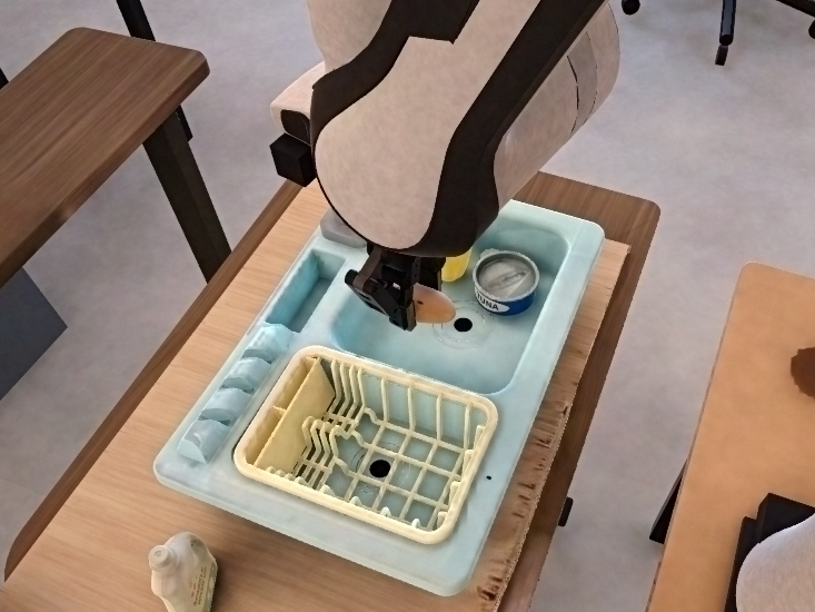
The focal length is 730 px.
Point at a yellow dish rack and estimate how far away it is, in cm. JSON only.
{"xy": [271, 445], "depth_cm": 57.4}
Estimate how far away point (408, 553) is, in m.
0.529
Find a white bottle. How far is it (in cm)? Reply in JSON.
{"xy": [198, 586], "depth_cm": 55.9}
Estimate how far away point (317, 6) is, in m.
0.382
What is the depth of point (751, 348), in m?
0.759
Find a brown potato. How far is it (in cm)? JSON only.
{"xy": [429, 302], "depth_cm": 61.5}
